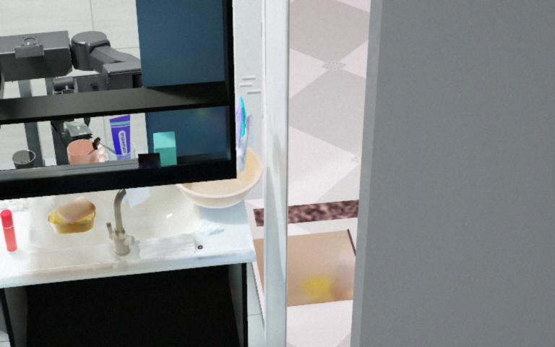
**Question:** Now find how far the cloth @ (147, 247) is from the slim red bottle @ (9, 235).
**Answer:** 0.42 m

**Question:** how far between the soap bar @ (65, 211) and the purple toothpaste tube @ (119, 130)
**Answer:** 0.33 m

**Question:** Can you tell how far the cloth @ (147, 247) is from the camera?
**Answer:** 3.52 m

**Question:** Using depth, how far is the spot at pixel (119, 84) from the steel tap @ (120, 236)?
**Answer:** 0.49 m

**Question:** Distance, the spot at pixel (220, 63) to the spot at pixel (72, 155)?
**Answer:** 0.49 m

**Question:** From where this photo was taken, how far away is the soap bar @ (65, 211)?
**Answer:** 3.34 m

